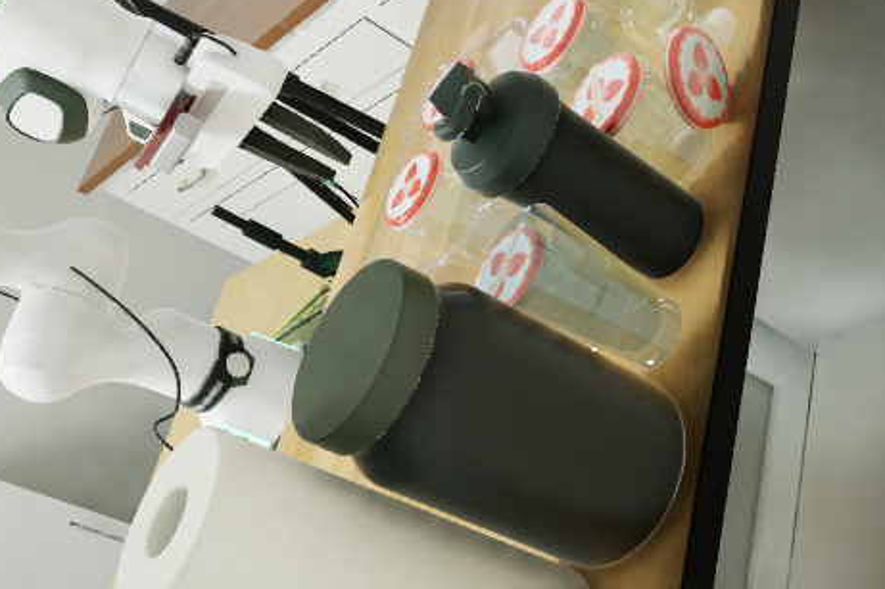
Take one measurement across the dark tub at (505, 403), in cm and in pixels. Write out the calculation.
Real span ≈ 13.1 cm
Edges: (486, 529), (578, 341)
Apparent span = √((578 − 486)² + (529 − 341)²) = 209 px
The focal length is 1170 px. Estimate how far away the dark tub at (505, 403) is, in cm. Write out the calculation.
Depth = focal length × real span / apparent span = 1170 × 13.1 / 209 = 73.3 cm
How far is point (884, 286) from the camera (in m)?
1.634
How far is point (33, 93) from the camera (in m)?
1.076
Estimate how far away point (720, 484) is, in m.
0.774
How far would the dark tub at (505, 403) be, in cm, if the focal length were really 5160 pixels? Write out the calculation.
Depth = focal length × real span / apparent span = 5160 × 13.1 / 209 = 323.4 cm
